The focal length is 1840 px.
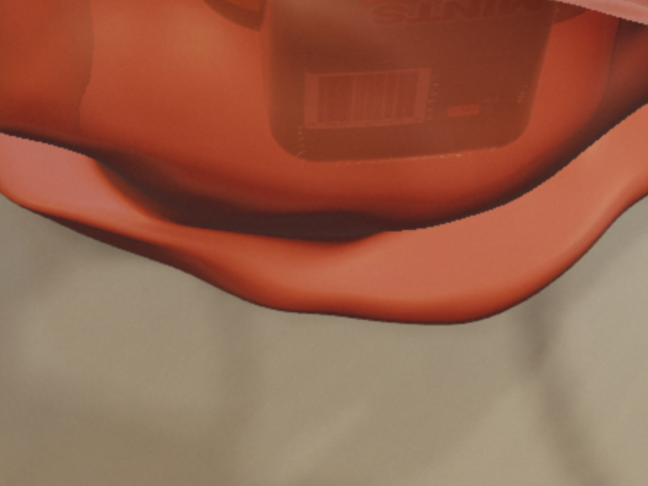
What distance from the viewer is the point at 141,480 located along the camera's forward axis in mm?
379

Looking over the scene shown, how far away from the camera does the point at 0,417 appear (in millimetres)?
386

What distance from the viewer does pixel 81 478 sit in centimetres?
37.9

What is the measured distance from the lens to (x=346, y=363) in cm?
39.4

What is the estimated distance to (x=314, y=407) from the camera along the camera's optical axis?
388 mm

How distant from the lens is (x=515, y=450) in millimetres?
384

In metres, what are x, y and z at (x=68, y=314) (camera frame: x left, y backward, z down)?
(0.055, -0.399, 0.015)

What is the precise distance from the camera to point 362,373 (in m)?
0.393

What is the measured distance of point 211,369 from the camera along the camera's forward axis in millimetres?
393

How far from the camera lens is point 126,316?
399mm
